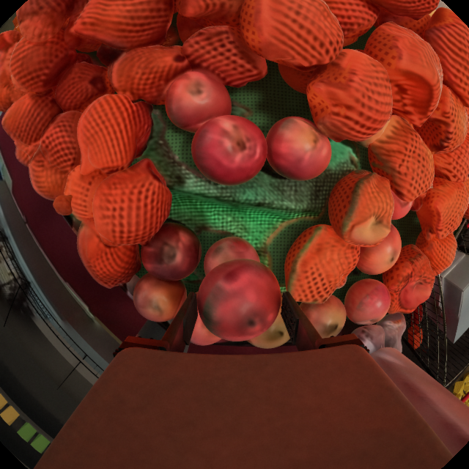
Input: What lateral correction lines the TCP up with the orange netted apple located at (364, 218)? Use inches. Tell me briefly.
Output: 5.3 inches right, roughly.
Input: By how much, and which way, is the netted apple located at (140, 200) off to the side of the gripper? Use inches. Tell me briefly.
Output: For the netted apple located at (140, 200): 4.1 inches left.
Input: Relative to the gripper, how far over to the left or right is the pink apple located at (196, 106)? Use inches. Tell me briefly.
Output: 1.8 inches left or so.
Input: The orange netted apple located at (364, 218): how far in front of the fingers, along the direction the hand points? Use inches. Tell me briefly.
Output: Still 0.8 inches.
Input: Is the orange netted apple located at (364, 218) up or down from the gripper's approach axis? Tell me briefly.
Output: Move up.
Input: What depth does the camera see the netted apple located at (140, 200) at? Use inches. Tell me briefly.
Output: Looks like 8.4 inches.
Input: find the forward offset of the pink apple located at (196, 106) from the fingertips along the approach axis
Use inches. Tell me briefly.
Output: Roughly 1.2 inches ahead of the tips.
